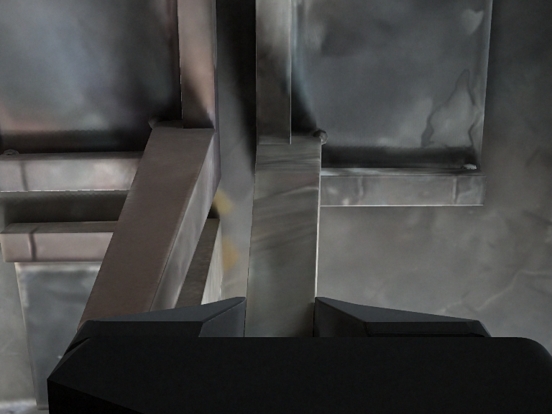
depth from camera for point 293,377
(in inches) 3.5 in
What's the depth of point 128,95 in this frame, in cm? 33.0 cm
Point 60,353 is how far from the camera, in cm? 37.3 cm
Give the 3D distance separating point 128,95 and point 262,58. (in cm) 7.3 cm
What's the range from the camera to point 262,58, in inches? 12.0 in
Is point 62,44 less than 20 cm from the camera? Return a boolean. False
